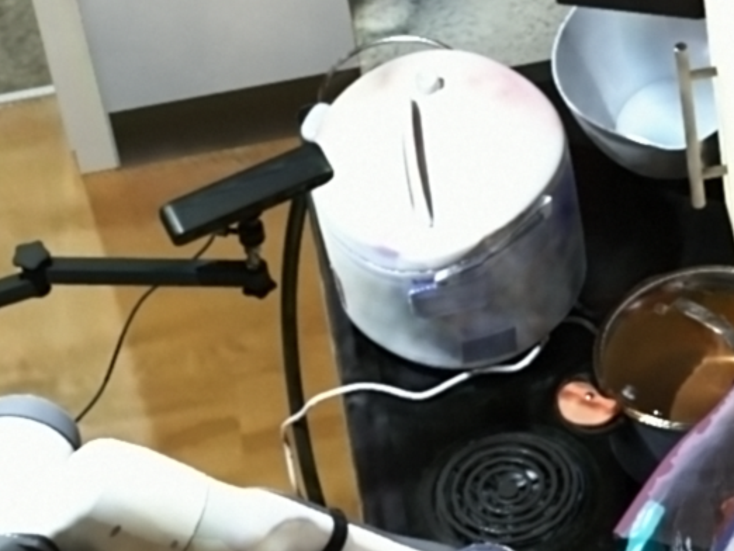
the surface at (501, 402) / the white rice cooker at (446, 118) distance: 1 ft.
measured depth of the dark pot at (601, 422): 16 ft.
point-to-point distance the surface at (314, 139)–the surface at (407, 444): 1 ft.
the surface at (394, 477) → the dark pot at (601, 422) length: 1 ft.
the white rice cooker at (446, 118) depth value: 16 ft.
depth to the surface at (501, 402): 17 ft.
